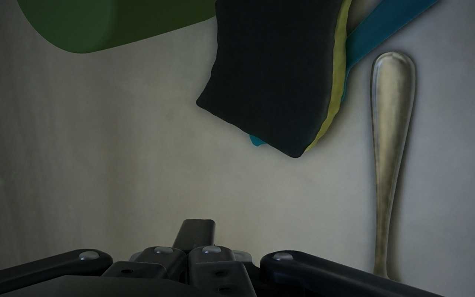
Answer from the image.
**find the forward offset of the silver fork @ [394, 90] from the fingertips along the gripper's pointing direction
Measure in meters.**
Something like 0.089 m.

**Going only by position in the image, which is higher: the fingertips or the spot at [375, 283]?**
In the image, the fingertips appear higher than the spot at [375, 283].

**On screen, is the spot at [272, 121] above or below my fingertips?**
In the camera image, the spot at [272, 121] is above the fingertips.

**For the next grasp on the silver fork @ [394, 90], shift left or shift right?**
Hmm, right.

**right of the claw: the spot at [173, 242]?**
no

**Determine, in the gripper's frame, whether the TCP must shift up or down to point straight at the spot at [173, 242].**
Shift down.

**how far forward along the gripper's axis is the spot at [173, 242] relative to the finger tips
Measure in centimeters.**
20.8 cm forward.

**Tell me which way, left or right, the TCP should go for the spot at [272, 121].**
Right, I think.

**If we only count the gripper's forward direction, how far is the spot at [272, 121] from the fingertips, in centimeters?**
Approx. 10.6 cm.

